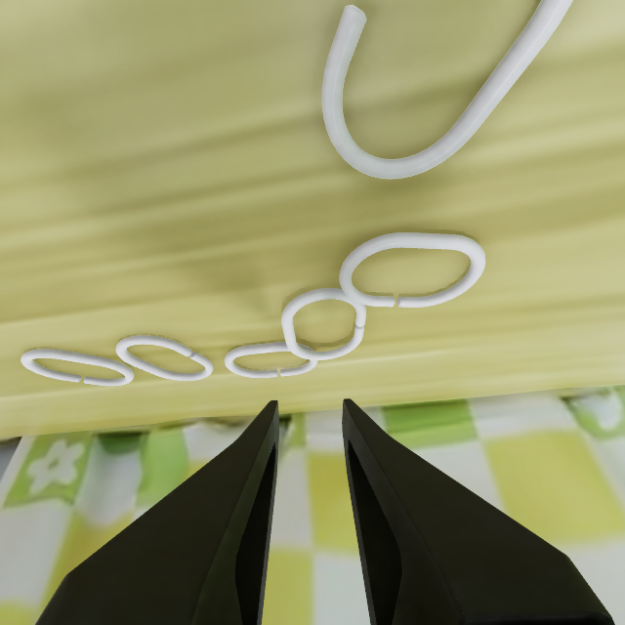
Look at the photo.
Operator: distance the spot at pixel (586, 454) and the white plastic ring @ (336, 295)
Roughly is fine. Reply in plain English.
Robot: Straight-line distance, the spot at pixel (586, 454) to the white plastic ring @ (336, 295): 24 centimeters.
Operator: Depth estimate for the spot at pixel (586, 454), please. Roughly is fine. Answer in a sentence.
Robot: The depth of the spot at pixel (586, 454) is 22 centimeters.
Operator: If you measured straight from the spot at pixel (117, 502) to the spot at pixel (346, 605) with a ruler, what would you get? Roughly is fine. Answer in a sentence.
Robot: The spot at pixel (117, 502) and the spot at pixel (346, 605) are 22 centimeters apart.
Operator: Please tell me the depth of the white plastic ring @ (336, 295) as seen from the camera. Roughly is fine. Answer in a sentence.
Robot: Judging by eye, the white plastic ring @ (336, 295) is 12 centimeters from the camera.
